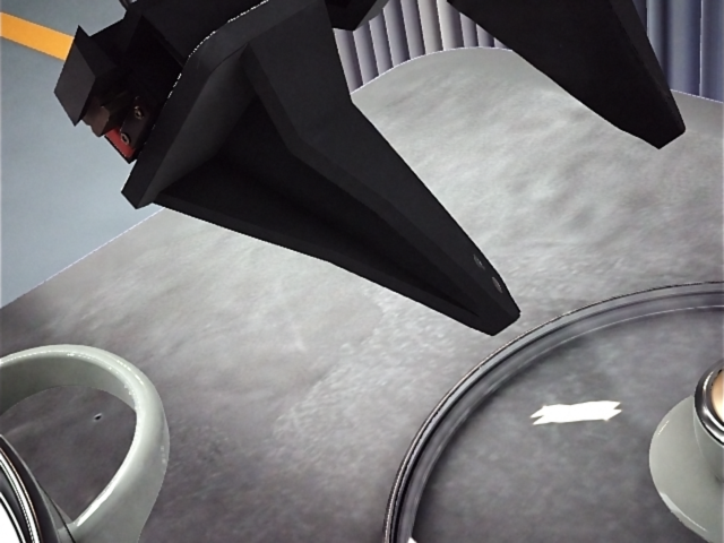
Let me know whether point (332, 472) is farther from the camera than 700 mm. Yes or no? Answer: No.
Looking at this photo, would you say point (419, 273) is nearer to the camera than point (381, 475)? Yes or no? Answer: Yes.
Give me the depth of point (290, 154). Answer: 216 mm.
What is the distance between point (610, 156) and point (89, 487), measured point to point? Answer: 289 mm.
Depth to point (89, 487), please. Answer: 387 mm.
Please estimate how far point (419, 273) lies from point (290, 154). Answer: 37 mm.
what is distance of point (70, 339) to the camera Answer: 464 mm.
